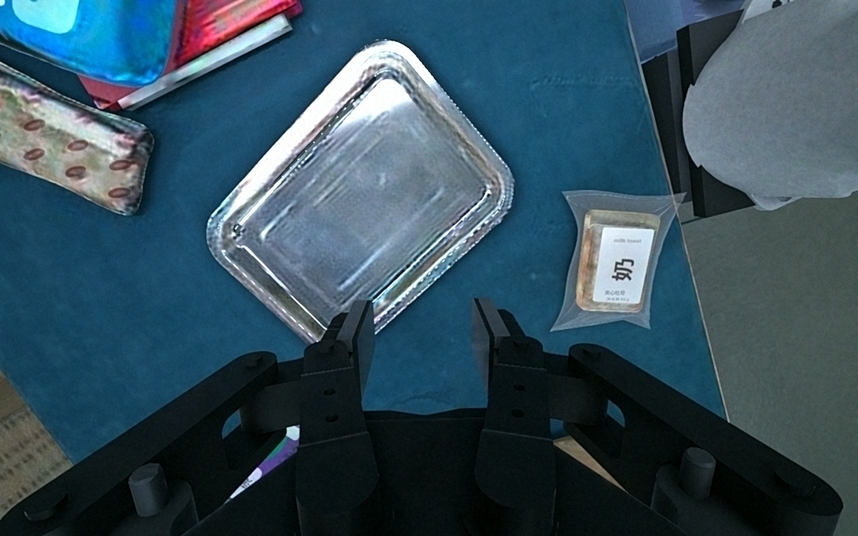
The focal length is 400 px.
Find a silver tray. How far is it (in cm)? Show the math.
Position in the image: (382, 230)
Edges: (262, 303), (459, 106)
Apparent span = √((459 - 262)² + (303 - 106)²) = 279 px
Real span ≈ 26.2 cm
Depth = focal length × real span / apparent span = 400 × 26.2 / 279 = 37.6 cm
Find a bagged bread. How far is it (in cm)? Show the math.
Position in the image: (623, 290)
Edges: (613, 321), (624, 194)
Apparent span = √((624 - 613)² + (321 - 194)²) = 127 px
Real span ≈ 12.3 cm
Depth = focal length × real span / apparent span = 400 × 12.3 / 127 = 38.7 cm
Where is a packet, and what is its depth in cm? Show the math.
Position in the image: (88, 159)
Edges: (48, 180), (82, 103)
Apparent span = √((82 - 48)² + (180 - 103)²) = 84 px
Real span ≈ 7.6 cm
Depth = focal length × real span / apparent span = 400 × 7.6 / 84 = 36.2 cm
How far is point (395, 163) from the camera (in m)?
0.38
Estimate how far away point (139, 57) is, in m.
0.29
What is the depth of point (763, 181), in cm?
33.6
